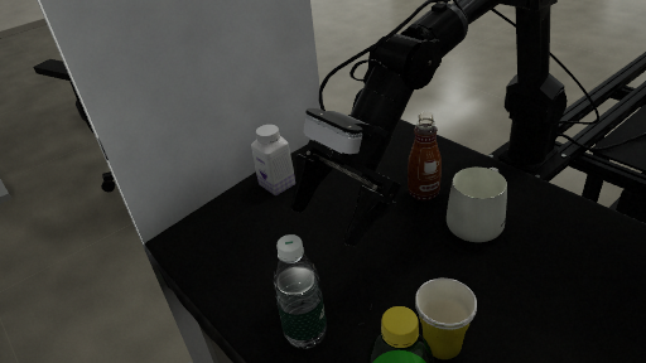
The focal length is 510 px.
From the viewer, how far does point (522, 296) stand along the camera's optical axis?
726 mm

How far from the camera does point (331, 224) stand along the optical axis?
887 mm

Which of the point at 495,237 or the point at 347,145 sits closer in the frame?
the point at 347,145

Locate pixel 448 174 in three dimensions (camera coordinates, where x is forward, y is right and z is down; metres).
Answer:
(0.969, 0.239, -0.013)

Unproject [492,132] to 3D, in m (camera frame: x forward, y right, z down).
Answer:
(2.416, 0.806, -0.231)

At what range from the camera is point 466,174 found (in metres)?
0.835

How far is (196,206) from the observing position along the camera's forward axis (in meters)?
0.953

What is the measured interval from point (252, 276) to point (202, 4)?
441 mm

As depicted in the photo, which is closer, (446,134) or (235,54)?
(235,54)

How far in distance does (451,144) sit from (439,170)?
19.1cm

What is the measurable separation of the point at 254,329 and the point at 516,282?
38.8cm

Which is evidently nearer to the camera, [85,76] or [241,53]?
[85,76]

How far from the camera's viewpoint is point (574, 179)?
82.09 inches

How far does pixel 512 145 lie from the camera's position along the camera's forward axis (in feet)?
3.268

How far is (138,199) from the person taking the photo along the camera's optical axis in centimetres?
85.3

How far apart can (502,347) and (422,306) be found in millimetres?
122

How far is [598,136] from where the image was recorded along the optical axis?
1.118m
